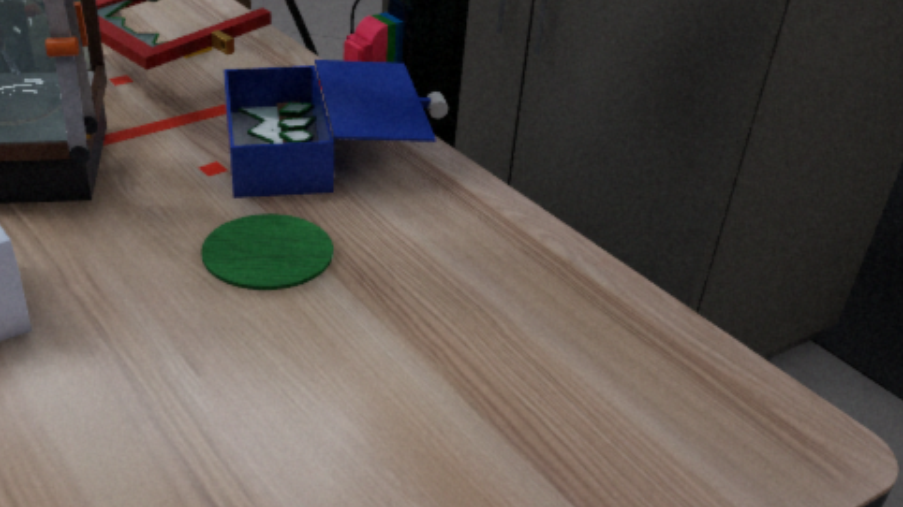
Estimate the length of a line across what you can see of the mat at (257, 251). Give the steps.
Real size ≈ 10.4 cm
Edges: (200, 251), (333, 251)
Apparent size = 333 − 200 = 133 px
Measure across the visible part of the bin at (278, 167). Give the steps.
Real size ≈ 19.9 cm
Edges: (228, 134), (443, 116)
Apparent size = √((443 − 228)² + (134 − 116)²) = 216 px
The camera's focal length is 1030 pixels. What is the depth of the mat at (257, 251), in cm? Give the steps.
Distance = focal length × real size / apparent size = 1030 × 10.4 / 133 = 80.5 cm
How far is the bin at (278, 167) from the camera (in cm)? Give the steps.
Distance = focal length × real size / apparent size = 1030 × 19.9 / 216 = 94.9 cm
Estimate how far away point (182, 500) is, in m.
0.610
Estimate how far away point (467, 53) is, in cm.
187.5
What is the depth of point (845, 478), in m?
0.623
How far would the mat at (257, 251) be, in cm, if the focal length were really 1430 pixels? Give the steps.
Distance = focal length × real size / apparent size = 1430 × 10.4 / 133 = 111.8 cm
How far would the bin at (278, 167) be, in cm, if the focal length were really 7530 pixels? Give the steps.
Distance = focal length × real size / apparent size = 7530 × 19.9 / 216 = 693.7 cm
